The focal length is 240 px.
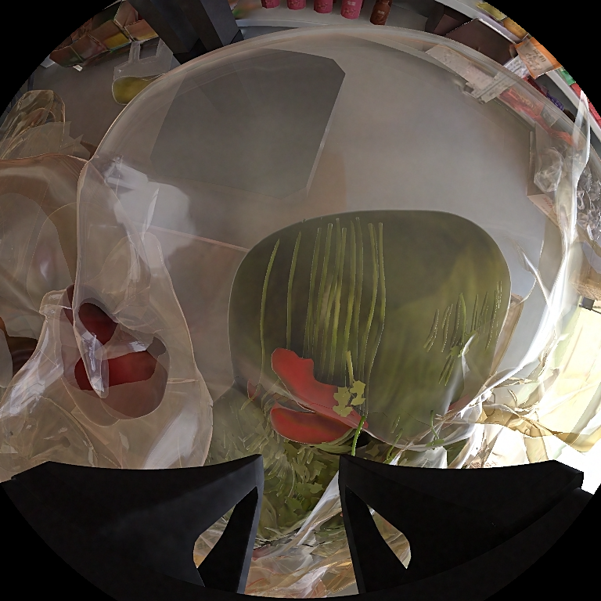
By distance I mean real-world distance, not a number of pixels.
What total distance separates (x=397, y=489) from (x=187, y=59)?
71.4 cm

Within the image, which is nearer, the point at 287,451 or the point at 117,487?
the point at 117,487

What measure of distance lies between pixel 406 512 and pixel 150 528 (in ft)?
0.12

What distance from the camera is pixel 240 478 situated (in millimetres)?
48

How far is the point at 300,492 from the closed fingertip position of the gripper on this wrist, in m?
0.10

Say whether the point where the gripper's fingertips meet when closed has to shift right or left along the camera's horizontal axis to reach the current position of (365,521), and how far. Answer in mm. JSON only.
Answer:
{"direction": "right", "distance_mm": 19}

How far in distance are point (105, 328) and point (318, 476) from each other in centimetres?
19.0

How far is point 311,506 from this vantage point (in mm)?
126

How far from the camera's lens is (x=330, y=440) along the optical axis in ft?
0.47

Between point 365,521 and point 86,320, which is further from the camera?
point 86,320

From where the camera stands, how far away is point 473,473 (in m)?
0.03

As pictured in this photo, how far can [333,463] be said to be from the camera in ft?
0.45

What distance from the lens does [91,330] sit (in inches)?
5.22

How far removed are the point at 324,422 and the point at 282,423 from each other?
0.03 meters

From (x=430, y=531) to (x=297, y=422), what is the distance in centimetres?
13.7

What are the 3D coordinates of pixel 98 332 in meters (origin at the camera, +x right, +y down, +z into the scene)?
(-0.151, 0.024, 0.136)

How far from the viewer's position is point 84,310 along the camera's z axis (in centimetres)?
12.1

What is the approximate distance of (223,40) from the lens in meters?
0.27

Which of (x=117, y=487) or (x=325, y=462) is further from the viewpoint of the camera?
(x=325, y=462)

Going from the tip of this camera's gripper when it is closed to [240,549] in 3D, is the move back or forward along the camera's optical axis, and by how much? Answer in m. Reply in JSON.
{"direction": "back", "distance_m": 0.036}

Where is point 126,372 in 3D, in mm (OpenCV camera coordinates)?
(-138, 57, 151)

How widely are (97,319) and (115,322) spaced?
0.03 metres

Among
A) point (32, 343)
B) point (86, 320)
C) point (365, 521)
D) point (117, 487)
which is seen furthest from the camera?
point (32, 343)

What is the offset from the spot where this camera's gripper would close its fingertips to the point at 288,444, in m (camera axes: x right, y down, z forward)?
(-0.009, 0.040, 0.078)

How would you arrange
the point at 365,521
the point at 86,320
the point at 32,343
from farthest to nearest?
1. the point at 32,343
2. the point at 86,320
3. the point at 365,521

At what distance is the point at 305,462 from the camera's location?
0.493 ft

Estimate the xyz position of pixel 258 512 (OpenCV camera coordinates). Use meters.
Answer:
(-0.014, 0.071, 0.058)
